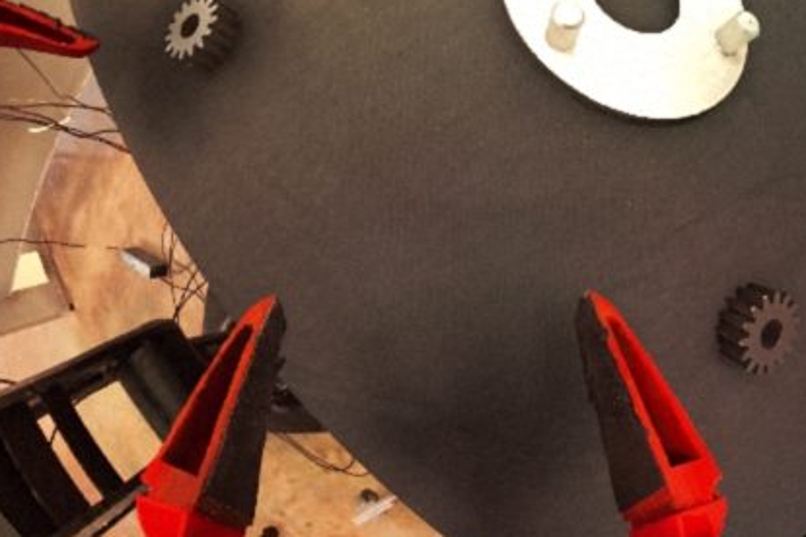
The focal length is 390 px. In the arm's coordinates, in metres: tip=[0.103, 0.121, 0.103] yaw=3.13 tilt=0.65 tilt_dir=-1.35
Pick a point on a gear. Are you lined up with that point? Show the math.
Gear: pixel (769, 314)
Spot straight below the gripper: (455, 278)
Offset right in the image ≈ 0.155 m
Offset up in the image ≈ -0.012 m
Image right, in the arm's axes = (cos(yaw), sin(yaw)) = (cos(3.13), sin(3.13)) = (-1.000, 0.012)
Image up, in the arm's axes = (-sin(yaw), cos(yaw)) = (-0.012, -1.000)
Move = offset right × image right + offset up × image up = 0.155 × (-1.000, 0.012) + (-0.012) × (-0.012, -1.000) = (-0.155, 0.014) m
Target = tip + move = (0.103, 0.121) + (-0.155, 0.014) = (-0.052, 0.135) m
Length of the move = √((-0.155)² + 0.014²) = 0.156 m
Lined up (within 0.02 m)? 0.156 ≥ 0.02, so no
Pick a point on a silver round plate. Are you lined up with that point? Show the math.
Silver round plate: pixel (610, 57)
Spot straight below the gripper: (455, 278)
Offset right in the image ≈ 0.074 m
Offset up in the image ≈ 0.104 m
Image right, in the arm's axes = (cos(yaw), sin(yaw)) = (cos(3.13), sin(3.13)) = (-1.000, 0.012)
Image up, in the arm's axes = (-sin(yaw), cos(yaw)) = (-0.012, -1.000)
Move = offset right × image right + offset up × image up = 0.074 × (-1.000, 0.012) + 0.104 × (-0.012, -1.000) = (-0.075, -0.103) m
Target = tip + move = (0.103, 0.121) + (-0.075, -0.103) = (0.028, 0.018) m
Length of the move = √((-0.075)² + (-0.103)²) = 0.127 m
Lined up (within 0.02 m)? 0.127 ≥ 0.02, so no
